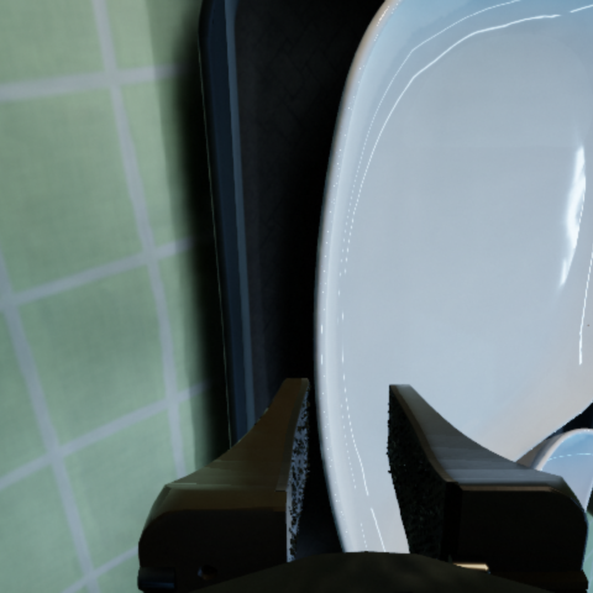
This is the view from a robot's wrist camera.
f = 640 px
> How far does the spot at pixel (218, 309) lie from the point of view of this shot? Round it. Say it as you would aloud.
Twenty centimetres
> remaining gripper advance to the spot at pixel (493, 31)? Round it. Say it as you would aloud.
Eleven centimetres
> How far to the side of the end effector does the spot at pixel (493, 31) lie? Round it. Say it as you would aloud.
Six centimetres right
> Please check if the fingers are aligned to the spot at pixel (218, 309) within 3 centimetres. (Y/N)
N
